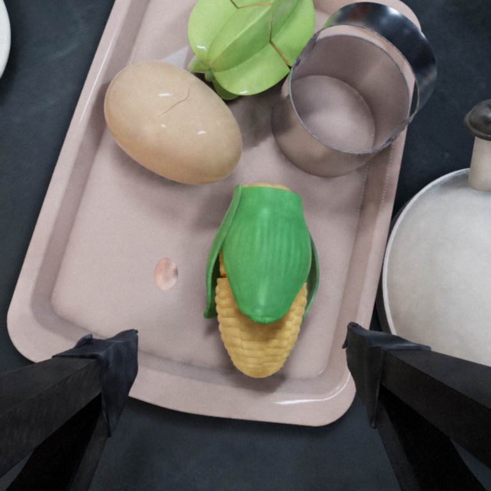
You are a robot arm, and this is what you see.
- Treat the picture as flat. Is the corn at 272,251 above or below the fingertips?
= Above.
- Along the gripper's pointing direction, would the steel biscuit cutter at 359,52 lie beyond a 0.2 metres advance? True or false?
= False.
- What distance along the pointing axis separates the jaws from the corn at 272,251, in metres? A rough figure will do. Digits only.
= 0.03
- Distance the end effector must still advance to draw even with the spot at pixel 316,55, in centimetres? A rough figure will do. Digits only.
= 11
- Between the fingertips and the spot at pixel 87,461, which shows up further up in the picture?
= The fingertips.
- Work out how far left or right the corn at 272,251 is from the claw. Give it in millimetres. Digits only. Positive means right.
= +11
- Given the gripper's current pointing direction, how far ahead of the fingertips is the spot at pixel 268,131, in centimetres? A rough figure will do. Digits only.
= 10
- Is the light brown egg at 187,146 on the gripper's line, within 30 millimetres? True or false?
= False.
